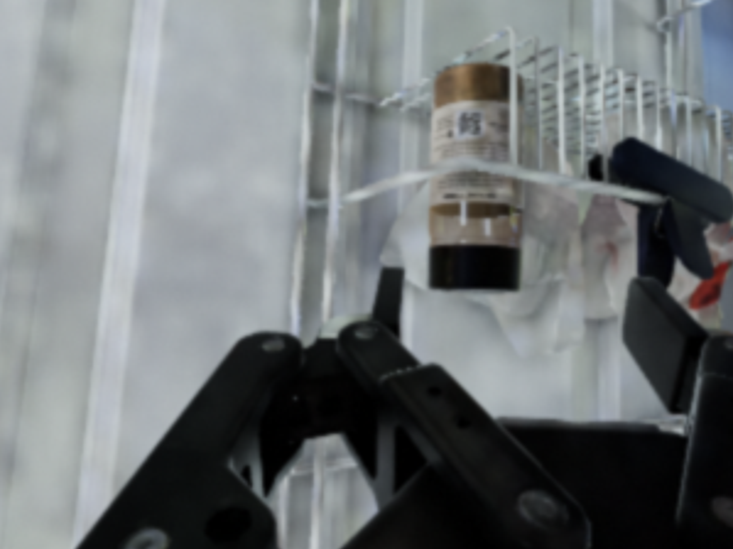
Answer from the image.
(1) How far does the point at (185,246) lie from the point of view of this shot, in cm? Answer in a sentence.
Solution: I'd say 26.7 cm.
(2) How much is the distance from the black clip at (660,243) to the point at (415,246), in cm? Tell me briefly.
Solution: About 12.5 cm.
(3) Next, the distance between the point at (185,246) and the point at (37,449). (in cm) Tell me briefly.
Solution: Somewhere around 10.0 cm.
